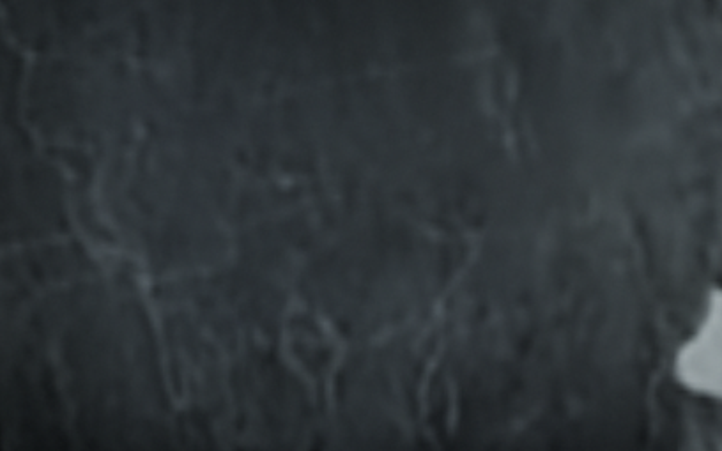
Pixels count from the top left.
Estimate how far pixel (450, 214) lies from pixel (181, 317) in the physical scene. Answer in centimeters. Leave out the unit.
2.7
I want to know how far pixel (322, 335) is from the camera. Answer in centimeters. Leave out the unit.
10.2
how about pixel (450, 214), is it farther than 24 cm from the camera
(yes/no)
No
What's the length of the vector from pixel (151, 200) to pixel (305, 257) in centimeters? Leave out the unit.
1.5
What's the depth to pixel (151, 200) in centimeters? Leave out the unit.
10.1
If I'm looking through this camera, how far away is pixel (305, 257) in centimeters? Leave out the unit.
10.1
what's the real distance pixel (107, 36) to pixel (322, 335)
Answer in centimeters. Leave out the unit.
3.3
